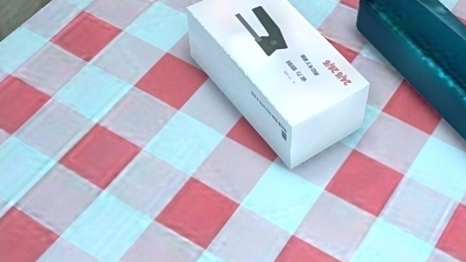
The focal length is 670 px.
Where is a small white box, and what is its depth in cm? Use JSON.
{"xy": [285, 82], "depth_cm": 43.4}
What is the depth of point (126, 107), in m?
0.48
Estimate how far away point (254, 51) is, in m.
0.45
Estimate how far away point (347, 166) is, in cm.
45.9
